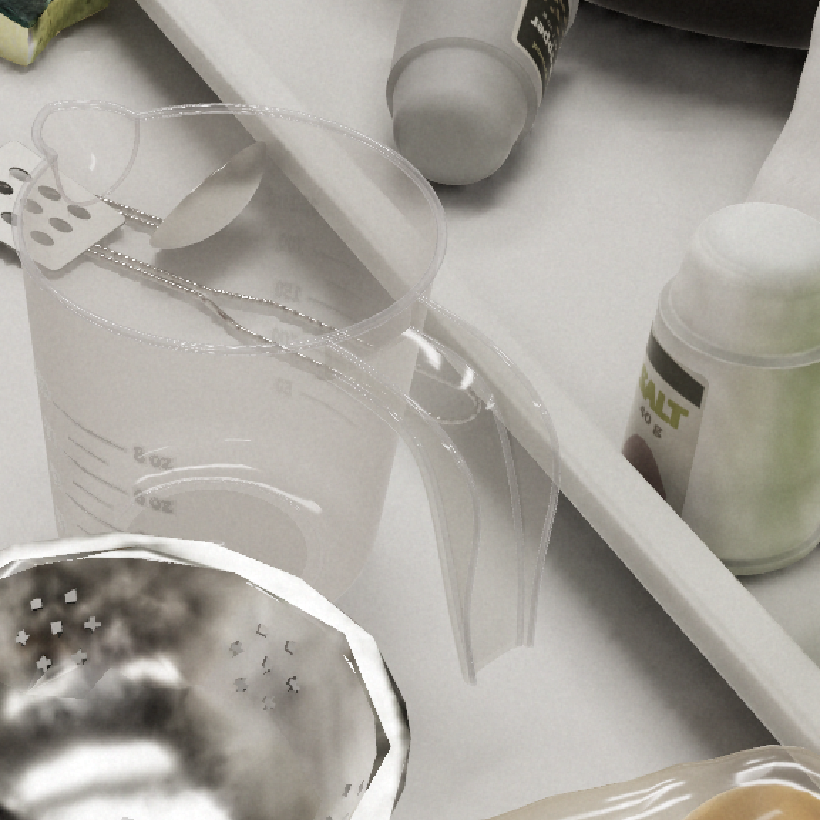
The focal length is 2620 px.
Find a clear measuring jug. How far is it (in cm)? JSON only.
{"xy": [205, 237], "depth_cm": 54.7}
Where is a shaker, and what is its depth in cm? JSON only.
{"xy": [513, 12], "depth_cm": 64.6}
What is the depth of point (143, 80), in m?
0.70
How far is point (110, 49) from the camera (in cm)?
71.5
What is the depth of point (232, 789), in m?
0.48
